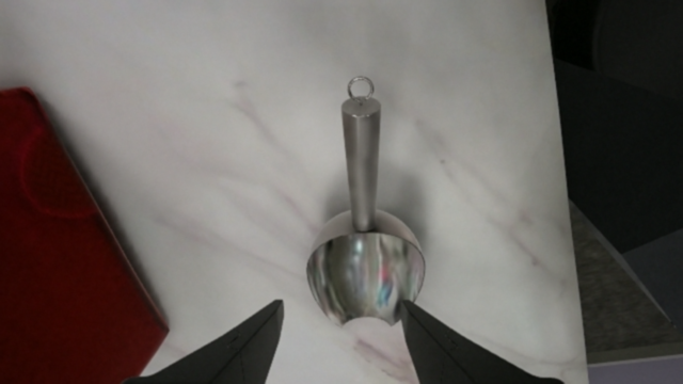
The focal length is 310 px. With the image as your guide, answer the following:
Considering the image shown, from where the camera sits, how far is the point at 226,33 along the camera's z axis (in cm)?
21.6

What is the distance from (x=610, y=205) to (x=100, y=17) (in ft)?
1.553

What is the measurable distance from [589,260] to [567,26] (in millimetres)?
895

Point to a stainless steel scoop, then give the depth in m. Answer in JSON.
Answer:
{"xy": [378, 262], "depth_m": 0.308}

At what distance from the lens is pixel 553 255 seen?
0.951 ft

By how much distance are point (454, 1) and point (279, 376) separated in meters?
0.499

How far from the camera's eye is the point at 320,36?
0.210 meters

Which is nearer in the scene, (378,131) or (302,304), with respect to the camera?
(378,131)

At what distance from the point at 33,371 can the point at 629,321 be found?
6.013 feet

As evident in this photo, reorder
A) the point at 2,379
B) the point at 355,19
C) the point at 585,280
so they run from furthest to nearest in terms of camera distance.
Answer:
the point at 585,280
the point at 2,379
the point at 355,19

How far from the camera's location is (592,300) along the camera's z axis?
125.5 cm

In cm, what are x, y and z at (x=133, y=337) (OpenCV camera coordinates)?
(-23.7, 16.6, 35.2)

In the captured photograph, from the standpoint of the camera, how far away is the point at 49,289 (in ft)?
0.854

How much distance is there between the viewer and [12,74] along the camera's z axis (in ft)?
0.829

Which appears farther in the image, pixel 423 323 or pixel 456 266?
pixel 456 266

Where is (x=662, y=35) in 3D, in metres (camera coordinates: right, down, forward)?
(0.619, -0.302, 0.596)

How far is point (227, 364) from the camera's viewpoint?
3.86 inches

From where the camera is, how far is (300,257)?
0.322 meters
